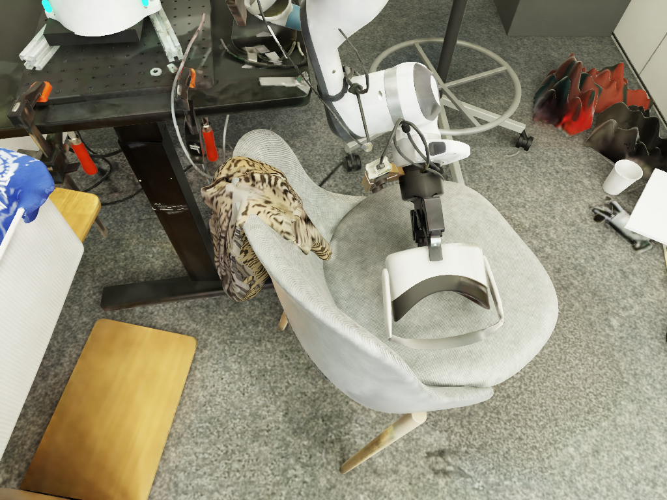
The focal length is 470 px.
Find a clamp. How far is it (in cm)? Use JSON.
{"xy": [193, 129], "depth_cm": 74.2}
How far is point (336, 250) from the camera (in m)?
0.967
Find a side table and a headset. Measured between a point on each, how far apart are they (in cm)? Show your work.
Side table: pixel (105, 399), depth ≈ 122.8 cm
Headset: pixel (425, 277), depth ≈ 77.7 cm
Offset in the image plane ≈ 83.0 cm
Depth offset = 122.8 − 77.7 = 45.1 cm
Distance = √(offset in the image plane² + depth offset²) = √(83.0² + 45.1²) = 94.5 cm
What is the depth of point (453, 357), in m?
0.841
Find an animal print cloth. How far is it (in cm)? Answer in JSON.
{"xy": [256, 185], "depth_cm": 59.6}
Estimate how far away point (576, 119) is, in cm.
180.0
